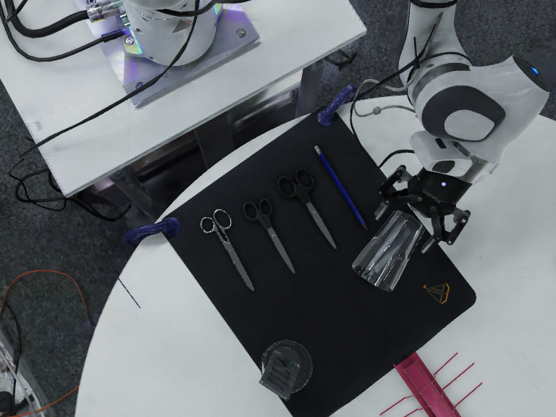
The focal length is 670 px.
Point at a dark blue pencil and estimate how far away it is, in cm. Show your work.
Location: (357, 216)
Edge pixels: (315, 146), (368, 231)
Apparent size = √((368 − 315)² + (231 − 146)²) = 100 px
Actual size ≈ 17.4 cm
Distance = focal length × actual size / apparent size = 670 × 17.4 / 100 = 116.6 cm
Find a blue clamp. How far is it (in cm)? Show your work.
Location: (136, 234)
Edge pixels: (124, 241), (180, 222)
Apparent size = √((180 − 124)² + (241 − 222)²) = 59 px
Actual size ≈ 10.1 cm
Distance = focal length × actual size / apparent size = 670 × 10.1 / 59 = 114.7 cm
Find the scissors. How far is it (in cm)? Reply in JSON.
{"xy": [300, 191], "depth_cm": 115.3}
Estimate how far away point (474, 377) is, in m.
1.111
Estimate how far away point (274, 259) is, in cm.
113.7
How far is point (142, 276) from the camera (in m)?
1.130
